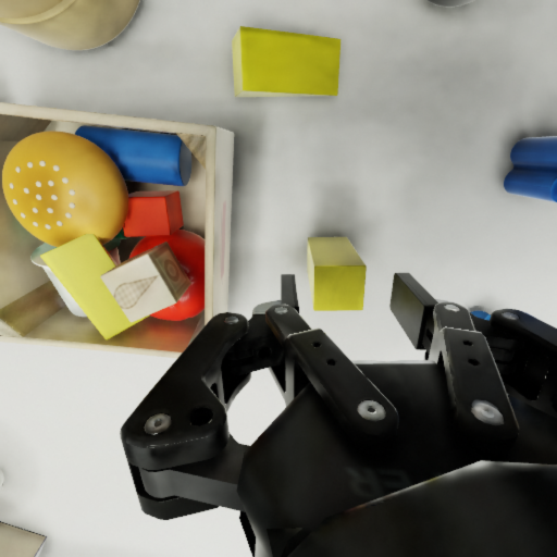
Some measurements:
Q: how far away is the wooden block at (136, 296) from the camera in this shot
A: 16.8 cm, roughly.
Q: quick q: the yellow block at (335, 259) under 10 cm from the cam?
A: no
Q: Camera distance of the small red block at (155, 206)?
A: Roughly 19.1 cm from the viewpoint.
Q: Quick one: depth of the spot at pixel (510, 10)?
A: Close to 18.2 cm.
